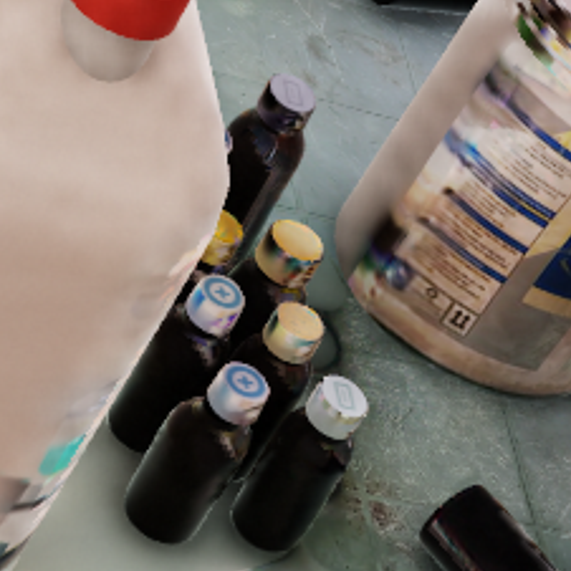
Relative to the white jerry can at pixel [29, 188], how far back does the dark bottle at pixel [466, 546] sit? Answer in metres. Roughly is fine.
0.4 m
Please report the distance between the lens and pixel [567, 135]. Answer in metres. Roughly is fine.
1.4 m
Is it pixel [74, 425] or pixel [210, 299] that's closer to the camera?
pixel [74, 425]
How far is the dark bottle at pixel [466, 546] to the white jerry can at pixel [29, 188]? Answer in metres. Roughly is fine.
0.4 m
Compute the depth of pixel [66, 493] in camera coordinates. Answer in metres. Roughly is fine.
1.4 m
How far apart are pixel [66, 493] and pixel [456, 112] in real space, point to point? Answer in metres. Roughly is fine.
0.3 m
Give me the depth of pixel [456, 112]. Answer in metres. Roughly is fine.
1.5 m
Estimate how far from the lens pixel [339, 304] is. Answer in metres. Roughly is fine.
1.6 m
